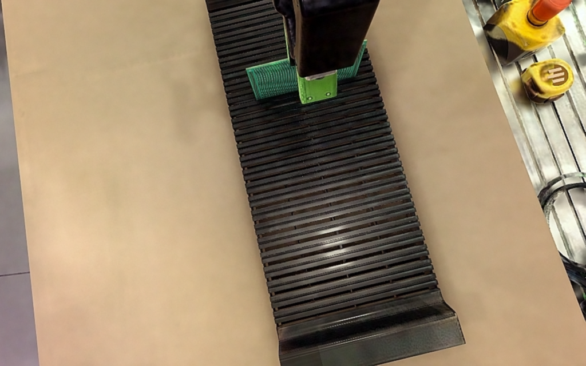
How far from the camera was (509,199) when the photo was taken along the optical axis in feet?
1.25

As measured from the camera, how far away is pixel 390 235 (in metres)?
0.38

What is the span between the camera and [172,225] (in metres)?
0.39

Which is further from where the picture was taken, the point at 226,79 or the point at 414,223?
the point at 226,79

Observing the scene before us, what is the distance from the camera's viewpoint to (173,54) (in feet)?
1.41

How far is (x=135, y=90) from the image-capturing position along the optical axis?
421 millimetres

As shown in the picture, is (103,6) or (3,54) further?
(3,54)

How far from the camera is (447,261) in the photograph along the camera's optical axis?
14.68 inches

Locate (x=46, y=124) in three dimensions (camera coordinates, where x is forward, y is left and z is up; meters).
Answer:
(0.418, 0.316, 0.074)

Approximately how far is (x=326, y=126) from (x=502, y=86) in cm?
36.1

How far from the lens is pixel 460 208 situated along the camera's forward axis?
38.2cm

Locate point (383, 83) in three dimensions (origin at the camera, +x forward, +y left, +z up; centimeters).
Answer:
(41.1, -11.4, 12.6)

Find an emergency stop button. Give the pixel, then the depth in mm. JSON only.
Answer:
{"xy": [539, 24], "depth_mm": 488}

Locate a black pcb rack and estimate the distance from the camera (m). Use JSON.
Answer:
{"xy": [344, 337], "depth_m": 0.318}

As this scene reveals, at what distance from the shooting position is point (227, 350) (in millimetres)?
365

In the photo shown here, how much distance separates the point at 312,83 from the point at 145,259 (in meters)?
0.30

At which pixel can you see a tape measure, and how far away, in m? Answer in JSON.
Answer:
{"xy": [543, 79], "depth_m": 0.502}

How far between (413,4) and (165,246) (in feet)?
1.44

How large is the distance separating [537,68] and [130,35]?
0.60 m

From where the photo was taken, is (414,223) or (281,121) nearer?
(414,223)
